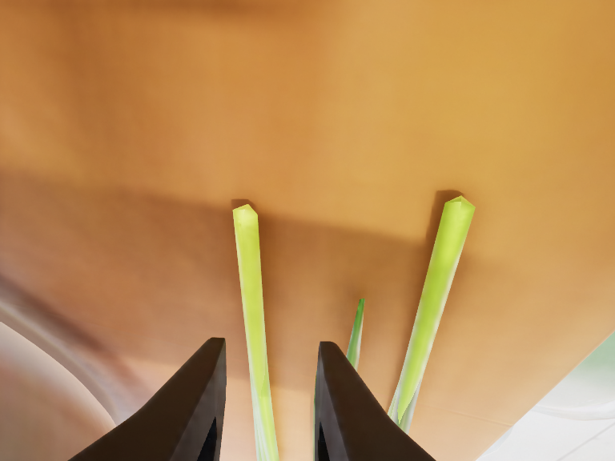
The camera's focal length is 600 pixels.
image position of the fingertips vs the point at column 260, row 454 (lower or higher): higher
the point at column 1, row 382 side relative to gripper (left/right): left
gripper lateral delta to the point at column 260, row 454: 0.9 centimeters to the left
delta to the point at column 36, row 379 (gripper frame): 6.1 centimeters to the left; 2.7 centimeters down; 2.5 centimeters forward
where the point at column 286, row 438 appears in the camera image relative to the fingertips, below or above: below
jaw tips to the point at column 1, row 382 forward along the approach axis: 1.5 centimeters
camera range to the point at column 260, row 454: 21.5 centimeters
